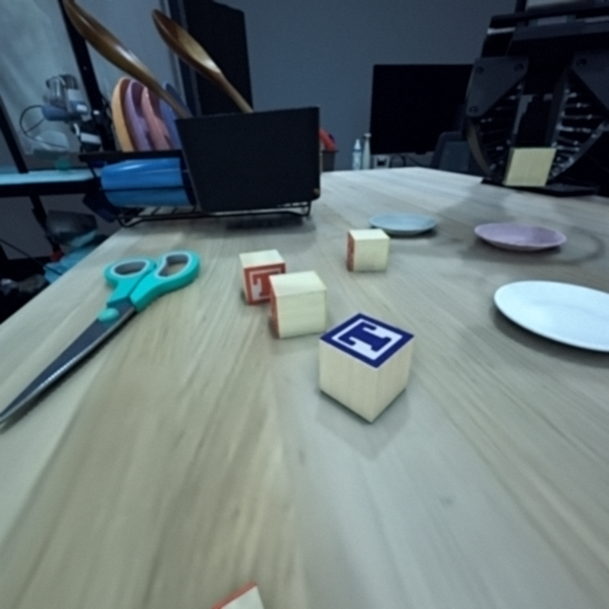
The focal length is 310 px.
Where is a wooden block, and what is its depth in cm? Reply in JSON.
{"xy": [520, 162], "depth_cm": 26.3}
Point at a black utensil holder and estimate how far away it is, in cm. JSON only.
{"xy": [226, 151], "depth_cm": 32.8}
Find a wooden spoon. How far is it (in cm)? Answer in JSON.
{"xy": [191, 57], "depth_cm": 30.9}
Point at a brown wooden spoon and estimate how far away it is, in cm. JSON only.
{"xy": [119, 55], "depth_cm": 30.2}
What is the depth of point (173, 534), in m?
0.097
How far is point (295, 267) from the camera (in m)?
0.289
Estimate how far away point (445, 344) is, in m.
0.177
